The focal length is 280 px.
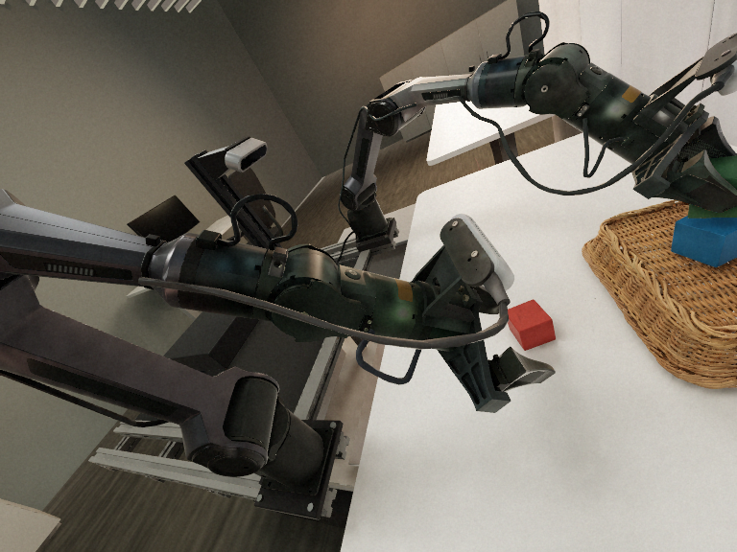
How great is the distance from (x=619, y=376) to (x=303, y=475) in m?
0.425

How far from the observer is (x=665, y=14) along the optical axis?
0.653 m

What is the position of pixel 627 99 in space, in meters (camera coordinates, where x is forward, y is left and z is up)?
(0.308, -0.284, 0.194)

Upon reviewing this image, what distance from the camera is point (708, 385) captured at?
0.309 metres

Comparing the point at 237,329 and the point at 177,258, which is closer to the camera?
the point at 177,258

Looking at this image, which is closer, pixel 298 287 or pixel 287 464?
pixel 298 287

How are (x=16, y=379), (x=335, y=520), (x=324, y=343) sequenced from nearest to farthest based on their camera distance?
(x=16, y=379) → (x=324, y=343) → (x=335, y=520)

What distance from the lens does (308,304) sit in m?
0.203

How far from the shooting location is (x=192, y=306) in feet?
0.651

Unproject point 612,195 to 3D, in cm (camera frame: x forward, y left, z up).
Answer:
(60.8, -52.9, 17.4)

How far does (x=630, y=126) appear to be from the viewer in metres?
0.312

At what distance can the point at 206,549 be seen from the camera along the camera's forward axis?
3.994ft

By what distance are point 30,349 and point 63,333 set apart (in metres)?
0.023

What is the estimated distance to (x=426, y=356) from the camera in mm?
520

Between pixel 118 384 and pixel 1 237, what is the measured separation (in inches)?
5.58

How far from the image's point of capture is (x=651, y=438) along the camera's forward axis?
306mm

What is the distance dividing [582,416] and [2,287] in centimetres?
58.1
